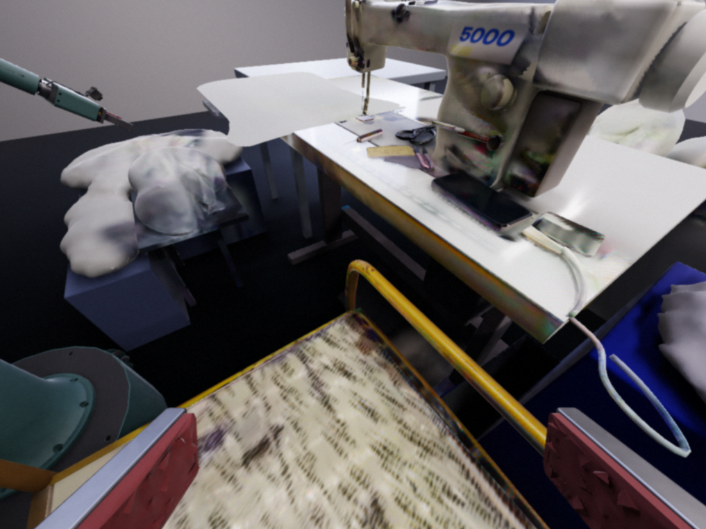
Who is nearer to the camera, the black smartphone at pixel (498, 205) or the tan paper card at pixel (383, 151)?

The black smartphone.

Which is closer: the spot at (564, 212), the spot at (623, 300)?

The spot at (564, 212).

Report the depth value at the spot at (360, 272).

433 mm.

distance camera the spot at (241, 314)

1146 mm.

